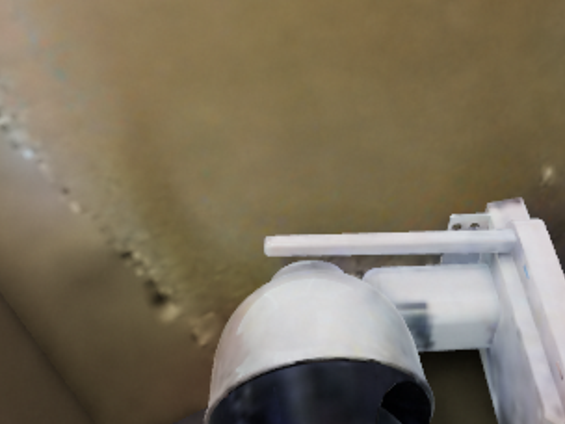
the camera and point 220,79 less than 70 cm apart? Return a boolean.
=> true
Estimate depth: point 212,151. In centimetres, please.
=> I'd say 50.1 cm.
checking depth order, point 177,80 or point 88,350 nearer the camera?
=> Point 177,80 is nearer.
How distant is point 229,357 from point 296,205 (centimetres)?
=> Around 14.5 cm.
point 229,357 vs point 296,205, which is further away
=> point 296,205
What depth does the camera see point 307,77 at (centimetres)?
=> Approximately 49.1 cm.
